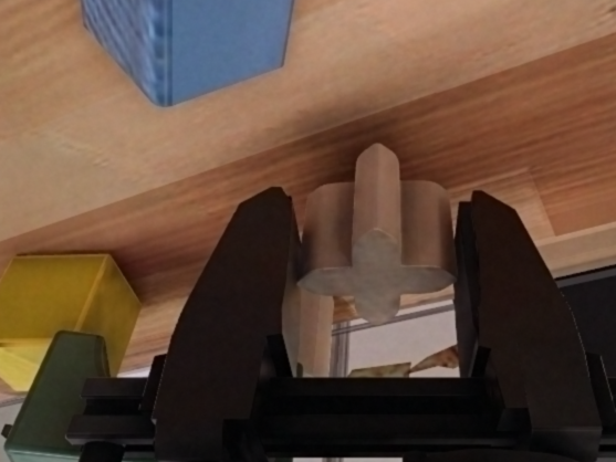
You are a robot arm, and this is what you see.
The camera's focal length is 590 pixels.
> Verify: width of the wooden plus > 4 inches? Return a boolean.
false
> Estimate how far from the lens the wooden plus is. Measure in inches. Round it. Just the number.
4
